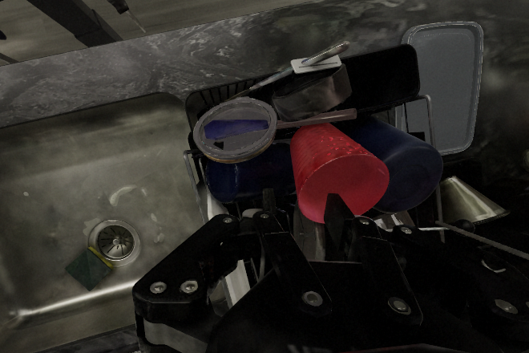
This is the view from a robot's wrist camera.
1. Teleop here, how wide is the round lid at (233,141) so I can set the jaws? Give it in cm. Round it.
It measures about 9cm.
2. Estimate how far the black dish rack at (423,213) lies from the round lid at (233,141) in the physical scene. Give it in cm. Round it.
About 27cm apart.
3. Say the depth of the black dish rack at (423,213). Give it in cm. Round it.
Maybe 33cm.
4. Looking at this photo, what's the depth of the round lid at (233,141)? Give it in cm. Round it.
It's about 25cm away.
